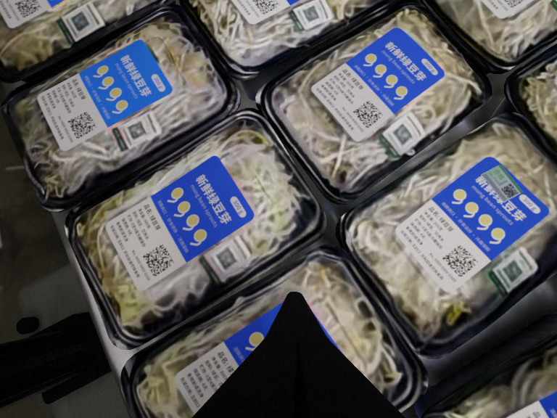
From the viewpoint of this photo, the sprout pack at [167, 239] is 0.236 m away.
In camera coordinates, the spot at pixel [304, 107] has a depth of 0.256 m.
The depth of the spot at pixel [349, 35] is 0.281 m.
